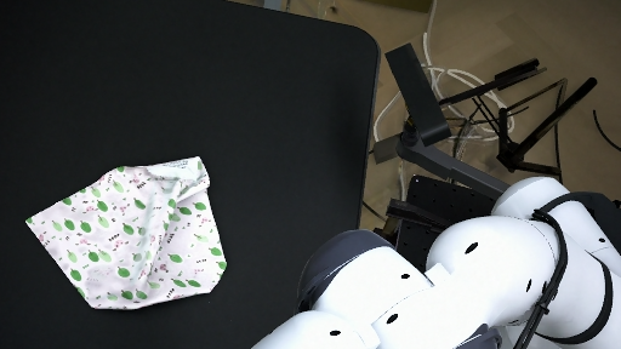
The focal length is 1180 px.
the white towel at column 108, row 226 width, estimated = 0.8 ft
